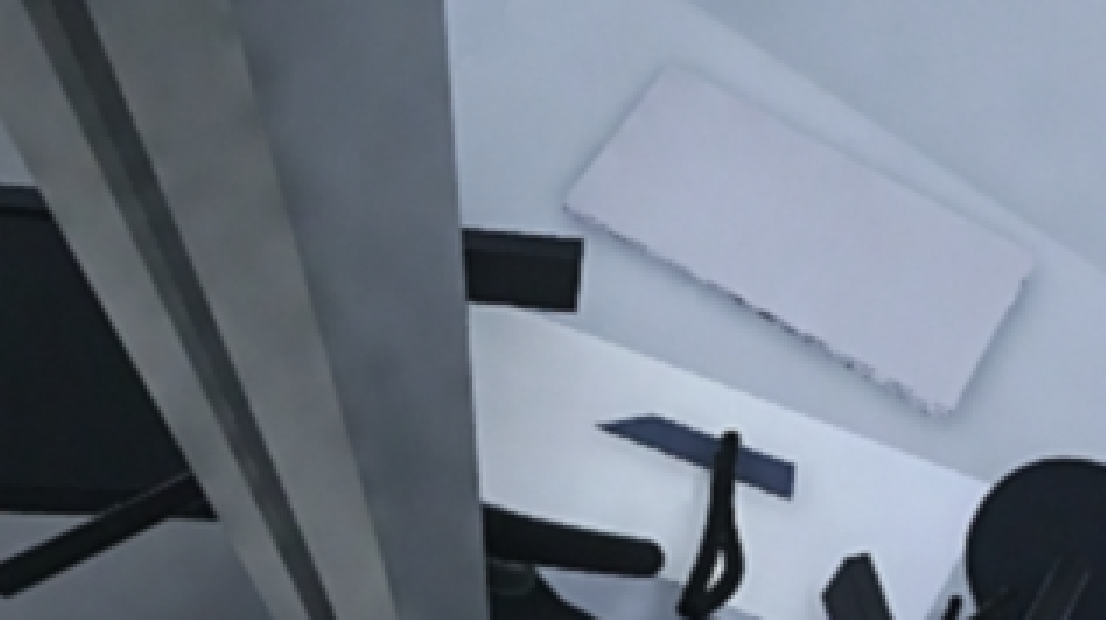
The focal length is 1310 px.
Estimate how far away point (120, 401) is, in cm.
34.7
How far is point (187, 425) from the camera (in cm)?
15.7
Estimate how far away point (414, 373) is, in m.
0.121
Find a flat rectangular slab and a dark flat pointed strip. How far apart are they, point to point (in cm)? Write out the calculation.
Flat rectangular slab: at (806, 197), depth ~ 45.6 cm
Dark flat pointed strip: at (631, 429), depth ~ 41.1 cm
Difference across the image ~ 10.2 cm
Depth difference = 45.6 - 41.1 = 4.5 cm
Total distance = sqrt(difference across the image**2 + depth difference**2) = sqrt(10.2**2 + 4.5**2) = 11.1 cm
